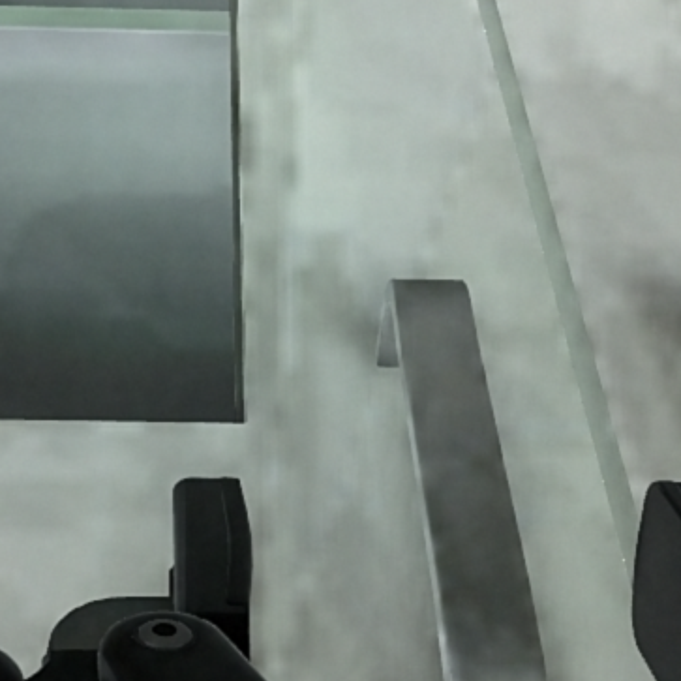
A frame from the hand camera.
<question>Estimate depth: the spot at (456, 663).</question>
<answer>18.4cm.</answer>
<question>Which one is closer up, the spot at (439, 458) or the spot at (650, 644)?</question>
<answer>The spot at (650, 644).</answer>
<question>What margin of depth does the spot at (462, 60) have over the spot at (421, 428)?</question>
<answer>13.0cm.</answer>
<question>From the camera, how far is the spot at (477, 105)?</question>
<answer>33.2cm.</answer>
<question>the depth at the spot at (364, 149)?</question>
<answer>31.4cm.</answer>
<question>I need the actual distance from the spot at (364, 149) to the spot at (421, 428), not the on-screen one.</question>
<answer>11.4cm.</answer>
